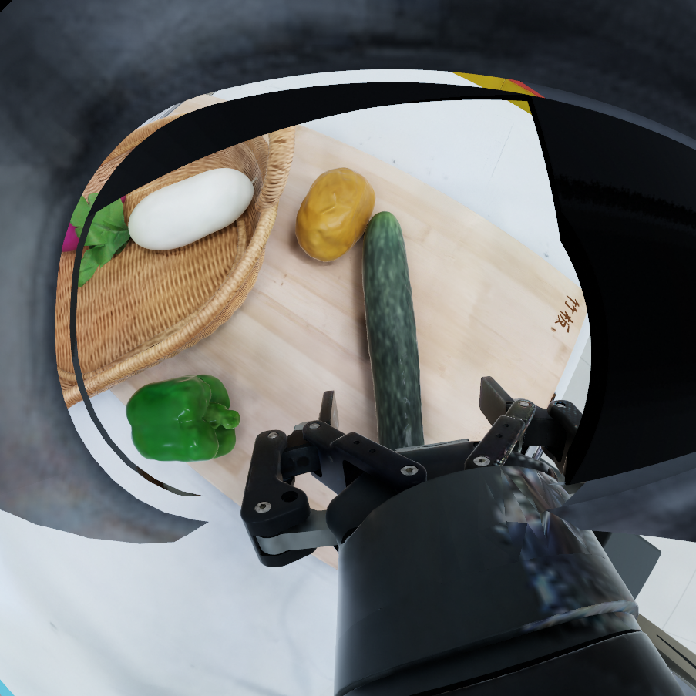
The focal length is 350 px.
<question>Check: the green bell pepper located at x=193, y=410 nearer than 7 inches to camera? (yes/no)</question>
<answer>no</answer>
<question>From where this photo was taken, how far away is the white radish located at x=203, y=205 (inches)?</question>
<answer>10.4 inches</answer>
<question>please estimate depth for the yellow-brown rounded vegetable located at x=328, y=200
In inches, please.</question>
<answer>9.8 inches</answer>
<question>How far is the green cucumber located at x=388, y=275 from where the picture was taken (inches)?</question>
<answer>10.1 inches</answer>
